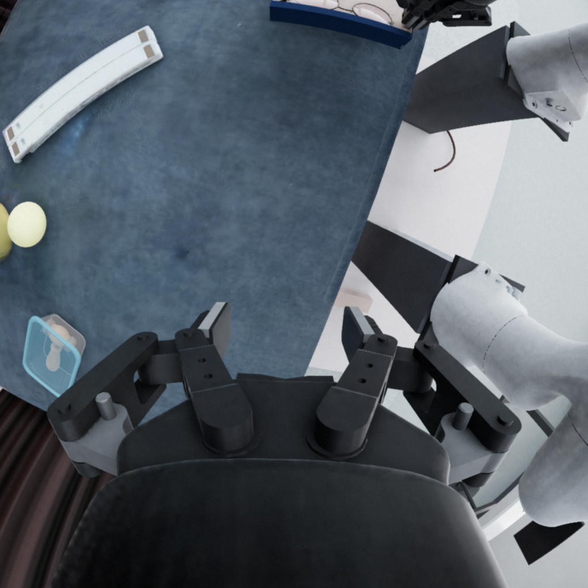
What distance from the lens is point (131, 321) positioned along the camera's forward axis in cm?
43.0

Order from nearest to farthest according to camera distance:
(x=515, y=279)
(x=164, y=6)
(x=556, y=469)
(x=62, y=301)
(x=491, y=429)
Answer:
1. (x=491, y=429)
2. (x=556, y=469)
3. (x=164, y=6)
4. (x=62, y=301)
5. (x=515, y=279)

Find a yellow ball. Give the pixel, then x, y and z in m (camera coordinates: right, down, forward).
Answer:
[23, 220], at (-0.405, -0.109, 0.289)

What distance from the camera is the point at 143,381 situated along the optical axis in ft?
0.342

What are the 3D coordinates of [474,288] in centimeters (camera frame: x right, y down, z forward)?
(28.6, -0.9, 39.8)

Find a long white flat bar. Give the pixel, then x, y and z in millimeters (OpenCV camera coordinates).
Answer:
[103, 79], at (-269, -302, 265)

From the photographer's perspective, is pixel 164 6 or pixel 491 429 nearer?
pixel 491 429

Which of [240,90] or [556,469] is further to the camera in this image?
[240,90]

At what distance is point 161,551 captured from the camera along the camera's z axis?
0.66 inches

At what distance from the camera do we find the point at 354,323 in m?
0.131

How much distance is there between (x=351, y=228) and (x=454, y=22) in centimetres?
31.5

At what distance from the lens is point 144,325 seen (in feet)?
1.427

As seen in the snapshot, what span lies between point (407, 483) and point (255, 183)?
0.387 metres

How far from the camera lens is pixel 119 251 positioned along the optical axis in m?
0.386

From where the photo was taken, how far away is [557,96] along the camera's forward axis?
25.7 cm

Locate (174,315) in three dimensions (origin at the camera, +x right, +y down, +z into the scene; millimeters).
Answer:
(-190, 34, 432)

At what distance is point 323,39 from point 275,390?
43.9 centimetres

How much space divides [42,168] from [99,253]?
189 millimetres

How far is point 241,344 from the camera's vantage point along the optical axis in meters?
0.461
